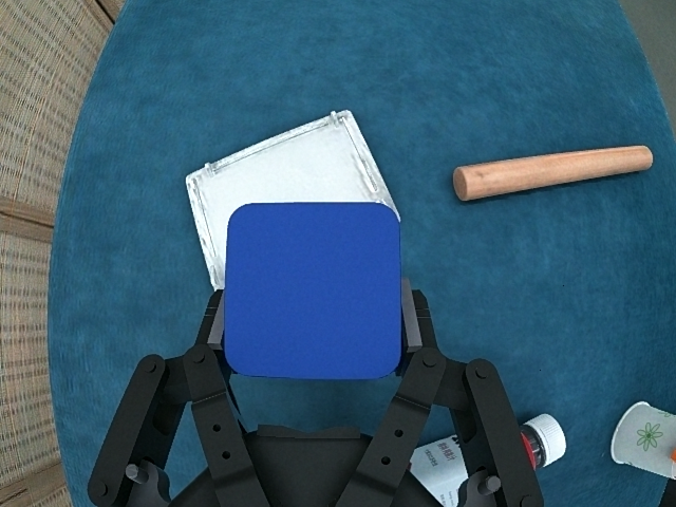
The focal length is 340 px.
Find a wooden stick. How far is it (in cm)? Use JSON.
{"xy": [533, 175], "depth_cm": 23.1}
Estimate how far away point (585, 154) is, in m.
0.23
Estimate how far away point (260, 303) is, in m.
0.11
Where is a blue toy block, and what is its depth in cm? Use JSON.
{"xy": [319, 321], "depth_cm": 10.9}
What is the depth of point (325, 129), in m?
0.25
